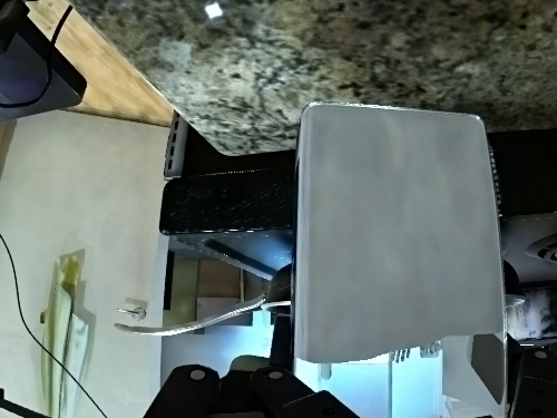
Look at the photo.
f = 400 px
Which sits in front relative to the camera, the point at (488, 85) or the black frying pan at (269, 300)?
the point at (488, 85)
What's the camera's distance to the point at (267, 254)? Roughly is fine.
40 cm
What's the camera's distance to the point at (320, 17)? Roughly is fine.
16 cm
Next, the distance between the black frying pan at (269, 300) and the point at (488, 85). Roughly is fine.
26 cm
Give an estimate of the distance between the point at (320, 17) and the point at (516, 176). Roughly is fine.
17 cm
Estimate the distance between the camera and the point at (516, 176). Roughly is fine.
24 cm
